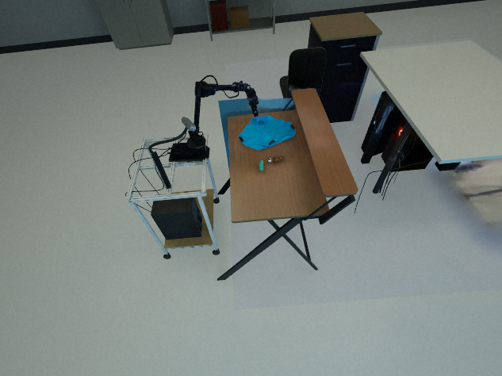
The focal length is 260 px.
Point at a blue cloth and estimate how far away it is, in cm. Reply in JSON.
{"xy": [276, 127], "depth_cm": 153.4}
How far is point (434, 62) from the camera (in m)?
1.84
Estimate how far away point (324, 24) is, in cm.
218.7
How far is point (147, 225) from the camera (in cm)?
151.9
